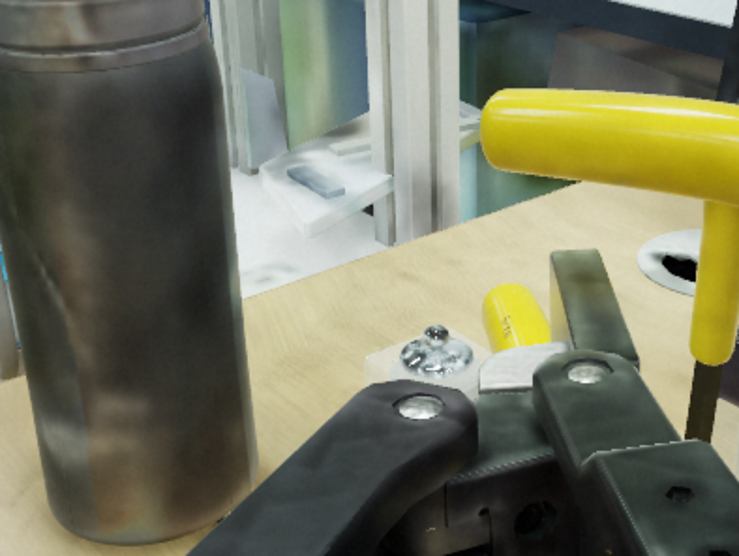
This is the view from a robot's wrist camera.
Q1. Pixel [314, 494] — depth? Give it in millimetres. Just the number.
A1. 108

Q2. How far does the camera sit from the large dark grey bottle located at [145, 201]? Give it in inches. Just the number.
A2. 15.3

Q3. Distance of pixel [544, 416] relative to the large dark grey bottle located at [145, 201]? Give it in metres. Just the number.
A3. 0.286

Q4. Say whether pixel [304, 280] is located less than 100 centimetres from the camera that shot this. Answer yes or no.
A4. Yes.

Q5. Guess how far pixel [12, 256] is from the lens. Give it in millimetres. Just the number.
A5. 408

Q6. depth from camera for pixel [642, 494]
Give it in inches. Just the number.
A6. 3.8

